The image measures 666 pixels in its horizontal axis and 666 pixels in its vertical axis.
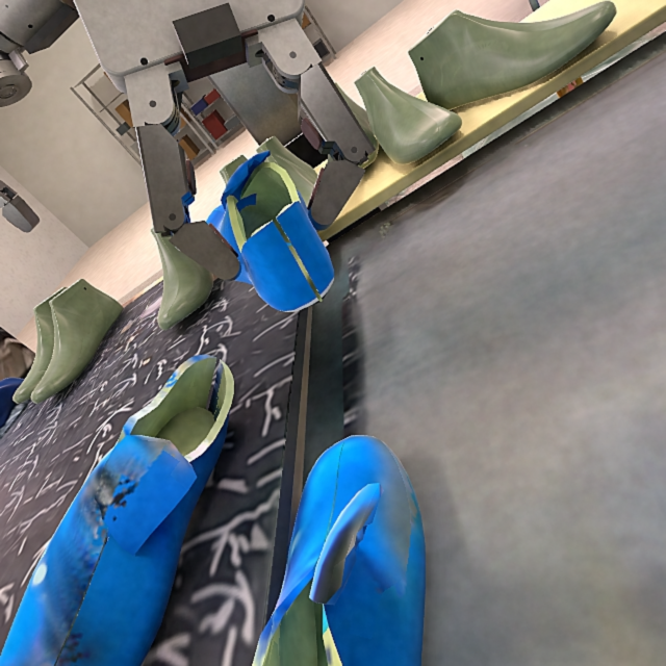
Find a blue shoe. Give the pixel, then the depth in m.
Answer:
[378, 524], 0.304 m

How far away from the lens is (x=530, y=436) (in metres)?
0.33

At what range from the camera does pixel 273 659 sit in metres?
0.25

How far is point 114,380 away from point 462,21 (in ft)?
2.08

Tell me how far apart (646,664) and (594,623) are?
2.5cm

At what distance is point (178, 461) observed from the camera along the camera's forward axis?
12.90 inches

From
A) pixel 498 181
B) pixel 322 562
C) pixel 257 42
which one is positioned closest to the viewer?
pixel 322 562

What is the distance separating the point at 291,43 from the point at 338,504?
325mm

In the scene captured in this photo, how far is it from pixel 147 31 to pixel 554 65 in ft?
1.40

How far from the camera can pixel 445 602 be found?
29.3cm

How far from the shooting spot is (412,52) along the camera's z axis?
68.8 centimetres

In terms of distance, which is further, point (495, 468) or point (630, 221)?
point (630, 221)

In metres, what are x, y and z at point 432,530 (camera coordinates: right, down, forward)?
(0.062, 0.122, 0.329)

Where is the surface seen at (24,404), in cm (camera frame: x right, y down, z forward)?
(-53.5, 12.4, 92.0)

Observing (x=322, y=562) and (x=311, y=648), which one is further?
(x=311, y=648)

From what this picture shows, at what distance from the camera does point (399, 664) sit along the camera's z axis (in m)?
0.25

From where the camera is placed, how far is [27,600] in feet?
1.01

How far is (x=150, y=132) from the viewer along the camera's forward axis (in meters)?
0.38
